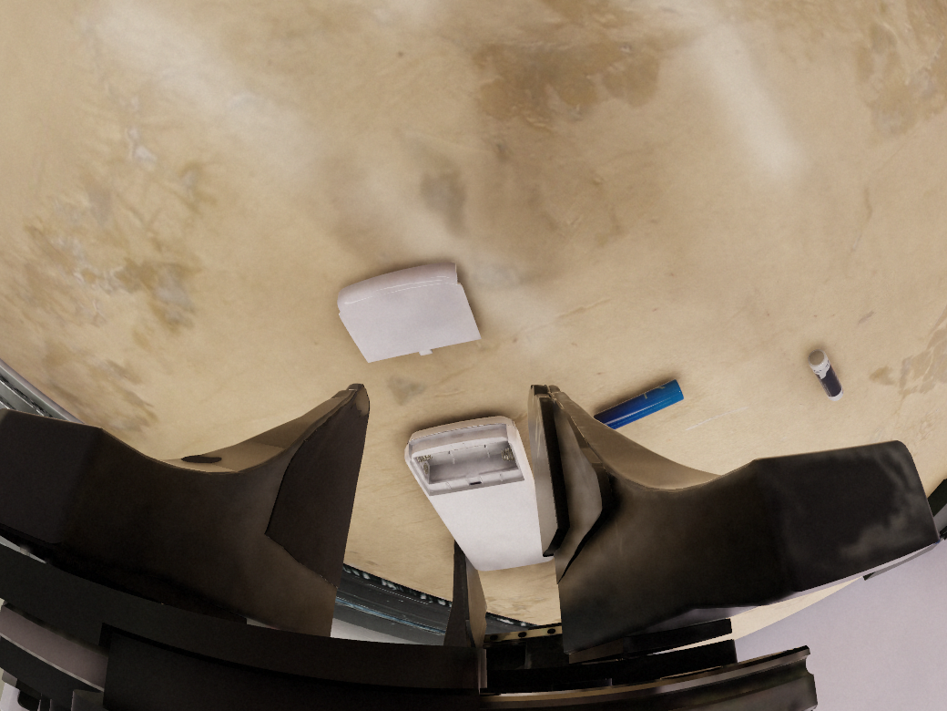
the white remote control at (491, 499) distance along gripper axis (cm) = 0.9
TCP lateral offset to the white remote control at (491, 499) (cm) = right: 1.3
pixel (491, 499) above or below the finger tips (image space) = below
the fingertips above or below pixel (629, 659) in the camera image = above
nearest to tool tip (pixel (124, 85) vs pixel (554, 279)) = pixel (554, 279)
